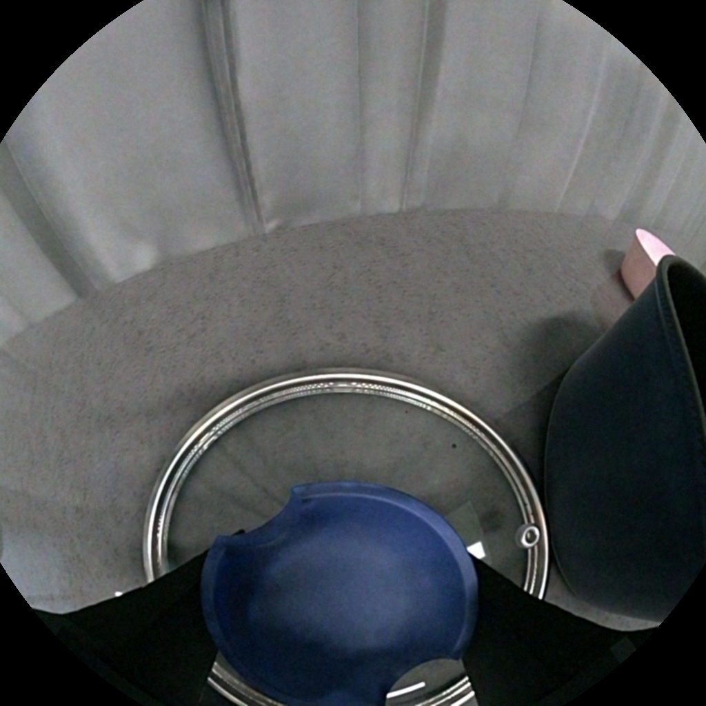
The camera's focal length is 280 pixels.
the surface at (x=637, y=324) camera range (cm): 6.4
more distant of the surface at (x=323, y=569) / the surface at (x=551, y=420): surface at (x=551, y=420)
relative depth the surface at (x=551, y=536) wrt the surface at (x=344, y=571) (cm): 2.9
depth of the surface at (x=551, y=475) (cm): 9.2
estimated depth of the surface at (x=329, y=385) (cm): 12.2
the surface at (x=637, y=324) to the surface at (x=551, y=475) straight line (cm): 7.0
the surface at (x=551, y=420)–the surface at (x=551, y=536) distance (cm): 5.4
